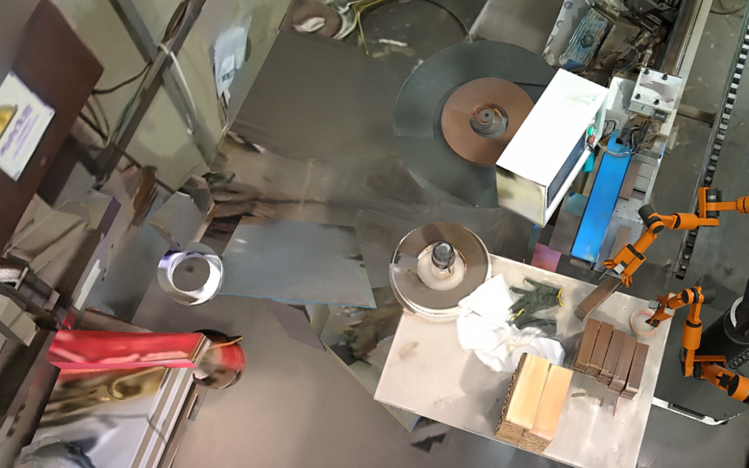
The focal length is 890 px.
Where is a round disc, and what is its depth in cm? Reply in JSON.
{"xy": [439, 299], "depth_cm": 353.2}
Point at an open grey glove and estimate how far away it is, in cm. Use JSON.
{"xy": [546, 297], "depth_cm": 351.4}
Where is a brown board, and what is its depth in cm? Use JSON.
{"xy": [625, 367], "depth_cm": 325.6}
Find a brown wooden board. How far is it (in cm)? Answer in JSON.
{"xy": [599, 295], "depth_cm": 337.1}
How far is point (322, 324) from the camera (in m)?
4.130
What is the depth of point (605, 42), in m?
3.896
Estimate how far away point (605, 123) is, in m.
3.634
